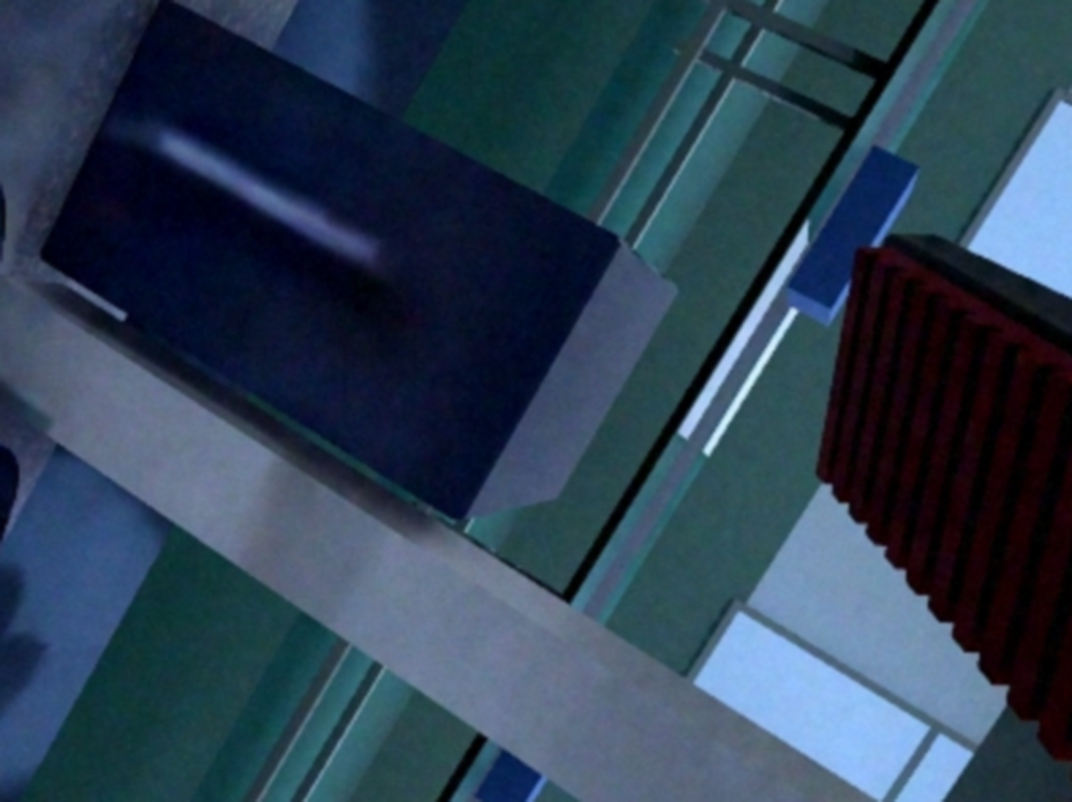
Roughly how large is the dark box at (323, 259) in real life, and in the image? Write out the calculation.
Real span ≈ 26.6 cm
Endpoints: (95, 133), (603, 415)
Apparent span = √((603 − 95)² + (415 − 133)²) = 581 px
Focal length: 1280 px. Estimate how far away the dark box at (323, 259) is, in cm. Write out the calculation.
Depth = focal length × real span / apparent span = 1280 × 26.6 / 581 = 58.6 cm
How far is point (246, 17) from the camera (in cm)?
61.4
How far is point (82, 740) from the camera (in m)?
0.943
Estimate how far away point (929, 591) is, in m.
0.096
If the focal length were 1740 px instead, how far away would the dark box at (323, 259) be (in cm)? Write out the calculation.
Depth = focal length × real span / apparent span = 1740 × 26.6 / 581 = 79.7 cm
